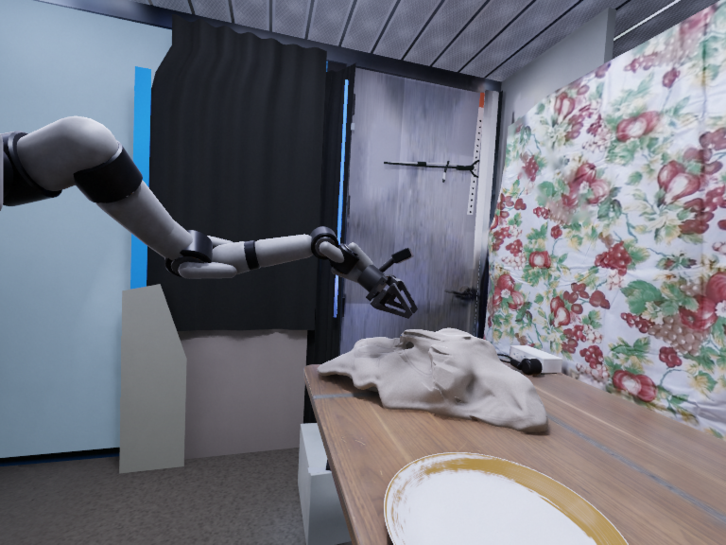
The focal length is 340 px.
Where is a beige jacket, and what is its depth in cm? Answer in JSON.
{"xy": [471, 384], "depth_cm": 71.8}
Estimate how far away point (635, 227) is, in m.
0.82
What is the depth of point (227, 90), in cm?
182.7
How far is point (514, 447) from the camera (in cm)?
58.6
